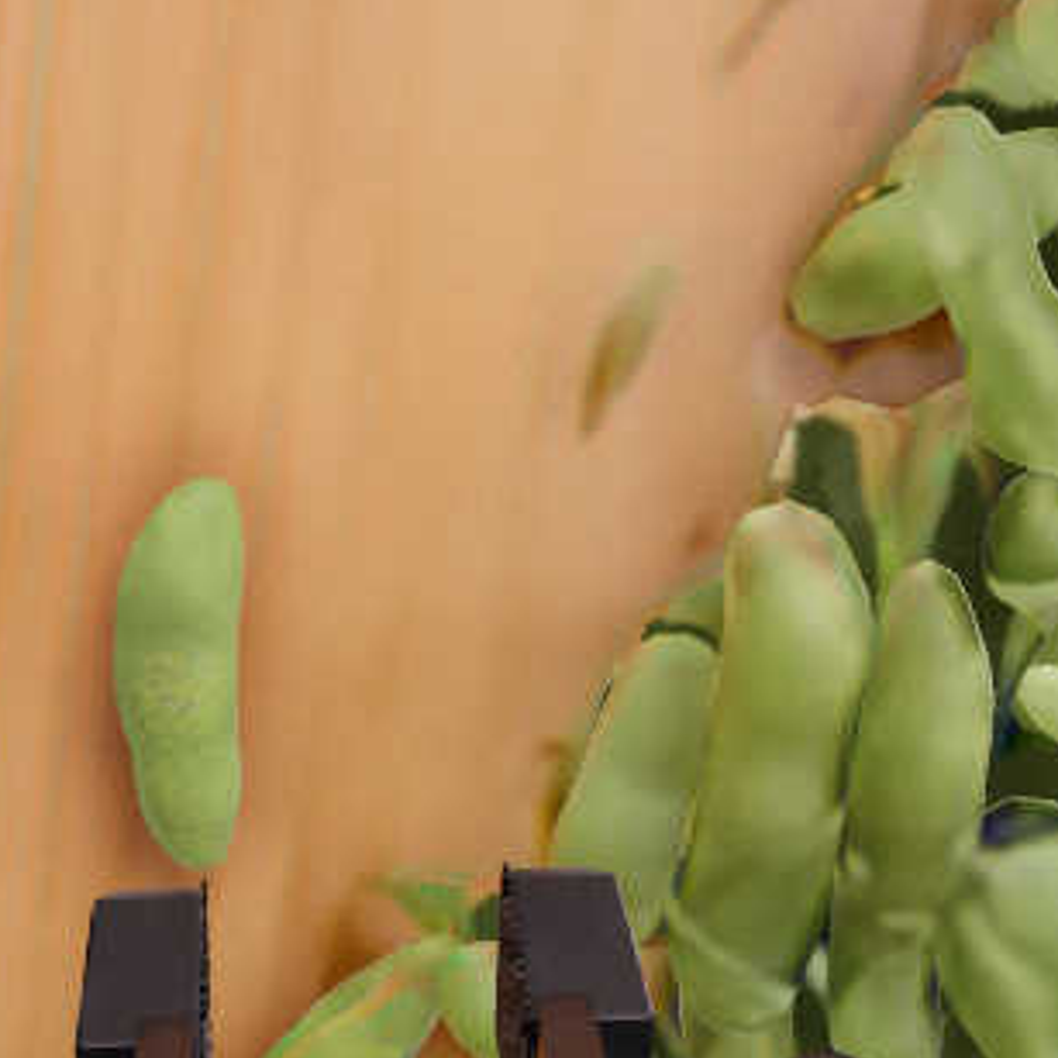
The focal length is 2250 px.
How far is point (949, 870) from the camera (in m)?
0.198
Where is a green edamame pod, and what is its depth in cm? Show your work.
Location: (149, 628)
Edges: (113, 670), (237, 672)
Size in the image = √((237 − 113)² + (672 − 670)²) = 124 px
Real size ≈ 1.1 cm
Distance from the camera = focal length × real size ÷ size in the image = 2250 × 1.1 ÷ 124 = 20.0 cm
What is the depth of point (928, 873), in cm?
19.8
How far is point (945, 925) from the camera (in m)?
0.200
